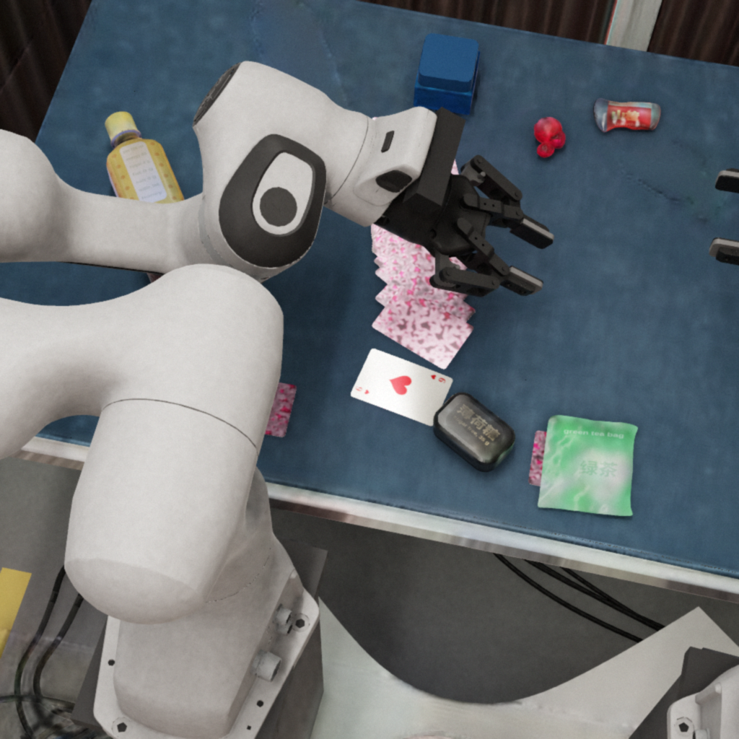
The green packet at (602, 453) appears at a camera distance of 1.32 meters.
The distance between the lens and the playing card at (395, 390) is 1.35 meters.
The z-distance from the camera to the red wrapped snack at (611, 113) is 1.50 meters.
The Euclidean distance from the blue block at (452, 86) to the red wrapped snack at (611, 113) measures 0.18 meters.
